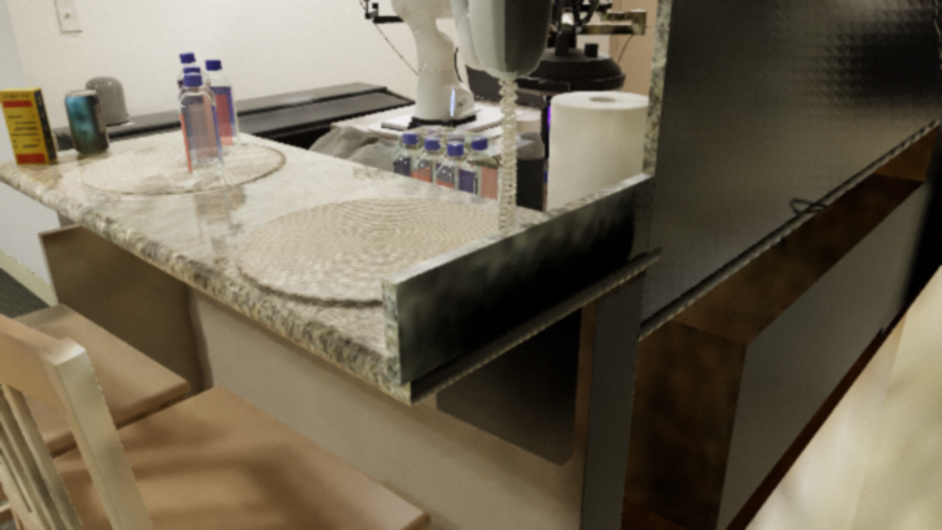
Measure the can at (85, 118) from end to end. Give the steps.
Physical size ≈ 13.0 cm
Edge pixels: (80, 90), (92, 154)
Size in pixels = √((92 − 80)² + (154 − 90)²) = 65 px
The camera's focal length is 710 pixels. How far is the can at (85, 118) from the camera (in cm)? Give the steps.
Depth = focal length × physical size / size in pixels = 710 × 13.0 / 65 = 142.0 cm
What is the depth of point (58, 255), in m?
1.51
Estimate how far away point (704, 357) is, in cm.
150.4
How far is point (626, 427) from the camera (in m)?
1.08
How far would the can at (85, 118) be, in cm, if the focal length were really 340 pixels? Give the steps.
Depth = focal length × physical size / size in pixels = 340 × 13.0 / 65 = 68.0 cm
